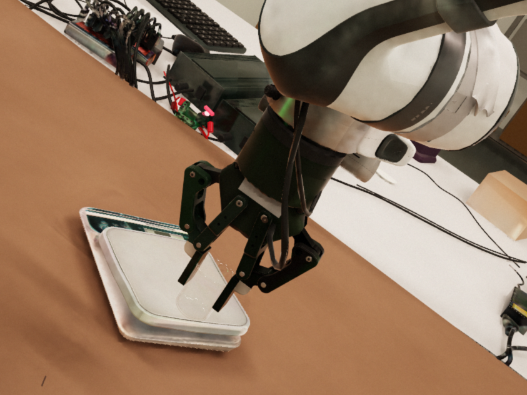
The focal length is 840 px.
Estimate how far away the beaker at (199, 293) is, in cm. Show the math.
Actual size ≈ 5.9 cm
Edges: (186, 317), (220, 260)
Size in the image = sqrt((220 - 186)^2 + (317 - 260)^2) = 66 px
Depth = focal length * actual size / size in the image = 840 * 5.9 / 66 = 75.1 cm
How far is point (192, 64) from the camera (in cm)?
144.9
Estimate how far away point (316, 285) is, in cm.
112.9
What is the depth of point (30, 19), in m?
1.393
